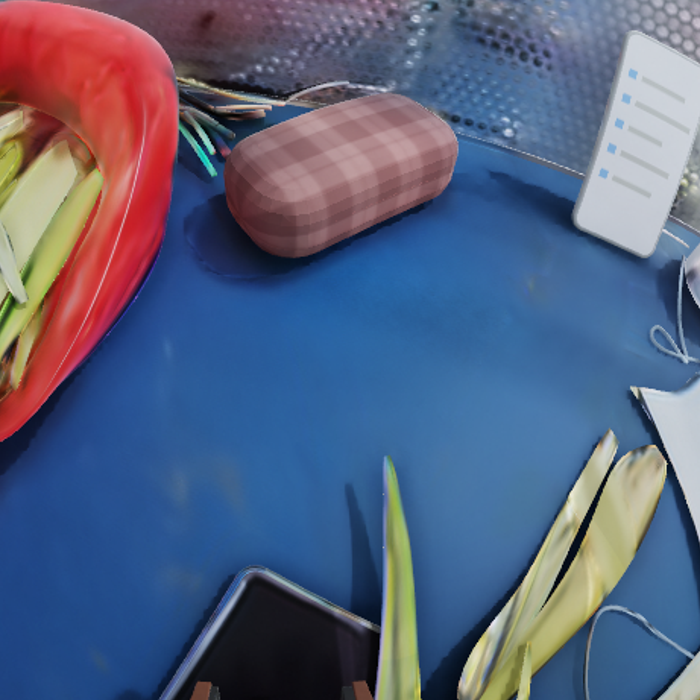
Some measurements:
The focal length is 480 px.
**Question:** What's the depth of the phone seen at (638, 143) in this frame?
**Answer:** 26.8 centimeters

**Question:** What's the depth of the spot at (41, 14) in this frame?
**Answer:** 23.5 centimeters

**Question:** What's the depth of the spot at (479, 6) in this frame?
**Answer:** 25.9 centimeters

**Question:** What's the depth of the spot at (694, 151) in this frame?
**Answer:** 28.8 centimeters

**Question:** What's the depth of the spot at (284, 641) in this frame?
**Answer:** 15.8 centimeters

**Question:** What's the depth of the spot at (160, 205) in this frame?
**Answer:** 23.7 centimeters

